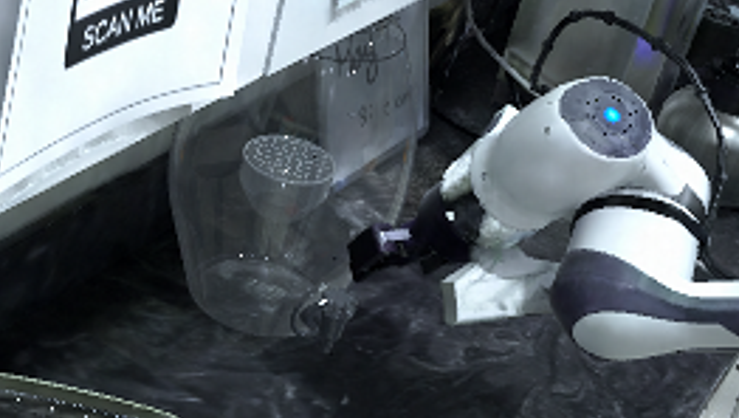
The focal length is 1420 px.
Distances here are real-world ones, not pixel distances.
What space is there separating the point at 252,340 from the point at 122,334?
137 millimetres

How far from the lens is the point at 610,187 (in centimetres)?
113.4

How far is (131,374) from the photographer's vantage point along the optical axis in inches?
54.44

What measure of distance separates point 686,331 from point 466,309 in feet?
0.596

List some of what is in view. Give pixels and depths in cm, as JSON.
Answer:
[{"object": "white qr code sign", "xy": [88, 49], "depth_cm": 73.5}]

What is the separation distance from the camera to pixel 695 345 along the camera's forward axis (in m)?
1.101

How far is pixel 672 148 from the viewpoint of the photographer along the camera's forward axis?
44.89 inches

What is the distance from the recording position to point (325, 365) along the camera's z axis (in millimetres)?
1474

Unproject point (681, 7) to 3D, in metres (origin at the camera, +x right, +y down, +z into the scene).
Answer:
(0.412, -0.269, 1.963)

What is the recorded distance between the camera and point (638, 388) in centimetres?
158.0

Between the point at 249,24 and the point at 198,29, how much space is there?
9.1cm

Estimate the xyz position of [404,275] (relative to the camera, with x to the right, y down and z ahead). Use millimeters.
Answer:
(39, 76, 1660)

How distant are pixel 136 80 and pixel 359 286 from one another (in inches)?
33.43

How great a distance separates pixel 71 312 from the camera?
4.737 feet

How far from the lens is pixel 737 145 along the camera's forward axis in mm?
1921
